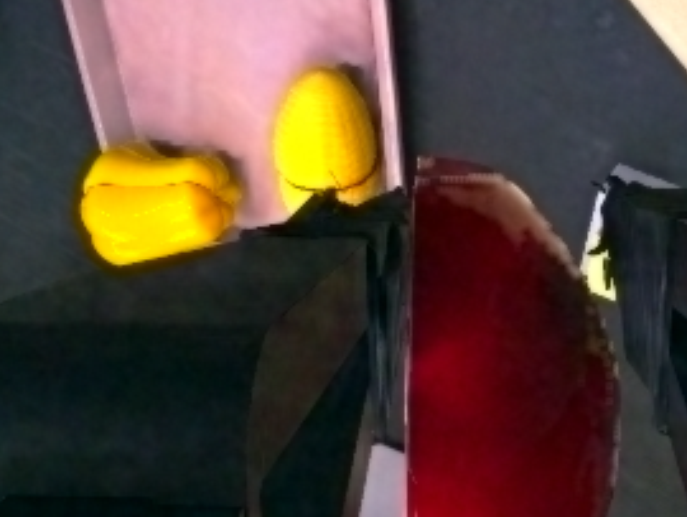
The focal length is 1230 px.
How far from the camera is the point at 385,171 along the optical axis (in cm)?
46.4

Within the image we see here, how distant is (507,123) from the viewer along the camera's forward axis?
433 mm

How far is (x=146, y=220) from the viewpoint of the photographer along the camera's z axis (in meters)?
0.50

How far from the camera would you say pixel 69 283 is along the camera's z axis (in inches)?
3.63

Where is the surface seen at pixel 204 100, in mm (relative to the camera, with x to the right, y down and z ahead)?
(-56, -64, 505)

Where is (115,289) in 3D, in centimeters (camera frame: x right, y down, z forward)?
(-1.6, 0.2, 9.0)

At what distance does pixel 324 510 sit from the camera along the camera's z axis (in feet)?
0.38

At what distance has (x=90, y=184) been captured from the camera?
19.97 inches

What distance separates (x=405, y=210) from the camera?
5.43 inches

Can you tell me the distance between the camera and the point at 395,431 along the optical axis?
0.57m

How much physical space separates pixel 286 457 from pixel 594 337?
4.2 cm

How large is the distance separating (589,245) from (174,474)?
359 mm

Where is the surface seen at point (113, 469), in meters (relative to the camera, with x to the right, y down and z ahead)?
(-0.013, 0.012, 0.075)

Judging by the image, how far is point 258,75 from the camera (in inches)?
18.91
